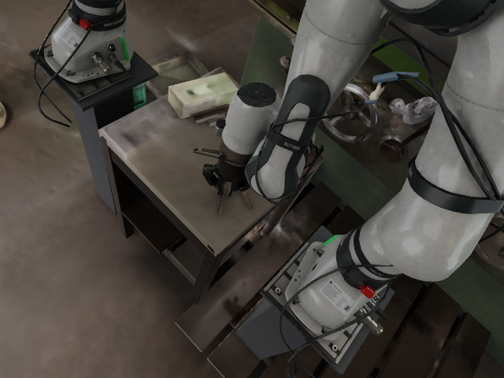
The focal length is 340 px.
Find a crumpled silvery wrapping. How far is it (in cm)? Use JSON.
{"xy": [427, 106], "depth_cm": 98.5}
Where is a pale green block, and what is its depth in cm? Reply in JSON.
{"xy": [202, 96], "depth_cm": 100.2}
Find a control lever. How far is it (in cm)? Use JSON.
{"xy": [387, 148], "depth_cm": 111.8}
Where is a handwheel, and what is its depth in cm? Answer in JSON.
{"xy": [362, 137], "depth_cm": 103.3}
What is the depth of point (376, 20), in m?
0.410
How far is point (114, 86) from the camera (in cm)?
92.6
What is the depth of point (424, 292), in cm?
162.1
